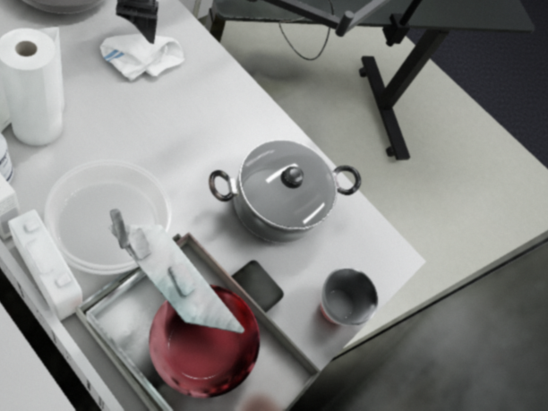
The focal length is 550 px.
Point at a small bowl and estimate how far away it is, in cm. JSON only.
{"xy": [342, 303], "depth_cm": 128.5}
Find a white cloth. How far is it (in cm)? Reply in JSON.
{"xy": [124, 48], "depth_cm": 145.0}
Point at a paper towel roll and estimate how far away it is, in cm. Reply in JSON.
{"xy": [33, 84], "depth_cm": 111.4}
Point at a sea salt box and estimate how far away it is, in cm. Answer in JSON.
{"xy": [1, 207], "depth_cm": 106.2}
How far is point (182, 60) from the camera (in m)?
1.530
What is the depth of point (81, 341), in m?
1.111
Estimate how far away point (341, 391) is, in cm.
123.2
